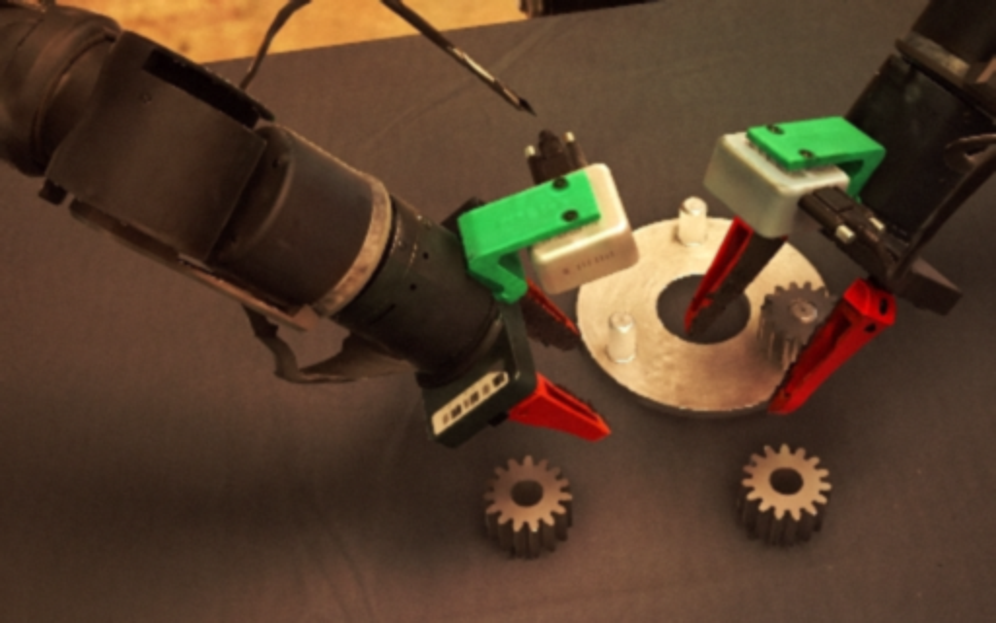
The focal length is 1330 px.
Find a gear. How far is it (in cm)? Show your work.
Location: (779, 499)
Opposite edges: (772, 544), (792, 455)
Span in the image = √((792 − 772)² + (544 − 455)²) = 91 px
Real span ≈ 4.3 cm
Distance = focal length × real span / span in the image = 1330 × 4.3 / 91 = 62.8 cm
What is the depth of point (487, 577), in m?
0.631
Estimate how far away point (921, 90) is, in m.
0.544
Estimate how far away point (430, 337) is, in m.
0.536
